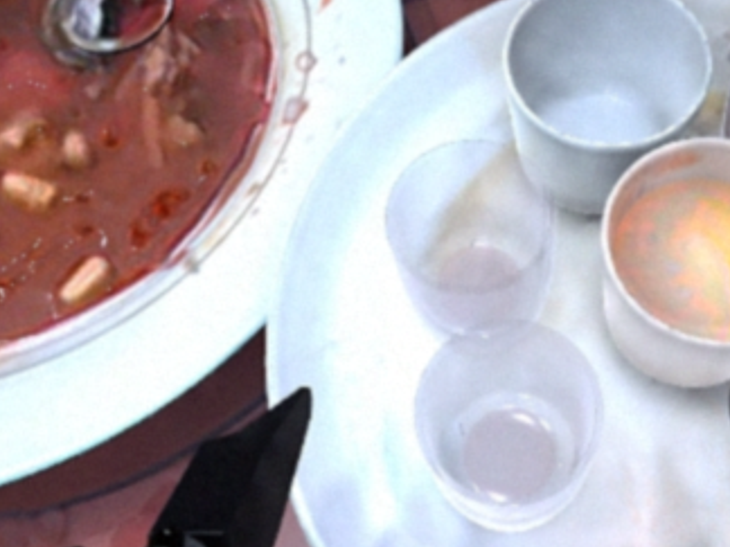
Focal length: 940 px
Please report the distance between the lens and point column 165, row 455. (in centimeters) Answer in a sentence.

The distance from the camera to point column 165, row 455 comes out to 44cm.

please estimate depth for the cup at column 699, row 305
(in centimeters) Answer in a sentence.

The image puts the cup at column 699, row 305 at a depth of 29cm.

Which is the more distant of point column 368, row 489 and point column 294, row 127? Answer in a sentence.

Of point column 368, row 489 and point column 294, row 127, the one with the larger depth is point column 294, row 127.

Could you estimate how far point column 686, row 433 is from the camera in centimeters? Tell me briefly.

The scene depth at point column 686, row 433 is 32cm.

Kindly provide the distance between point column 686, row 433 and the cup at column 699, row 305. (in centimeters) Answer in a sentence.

distance from point column 686, row 433 to the cup at column 699, row 305 is roughly 6cm

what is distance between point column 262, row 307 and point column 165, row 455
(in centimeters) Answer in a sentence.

Measured point to point, point column 262, row 307 and point column 165, row 455 are 11cm apart.

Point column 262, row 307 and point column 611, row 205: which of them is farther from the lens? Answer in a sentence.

Of point column 262, row 307 and point column 611, row 205, the one farther from the camera is point column 262, row 307.

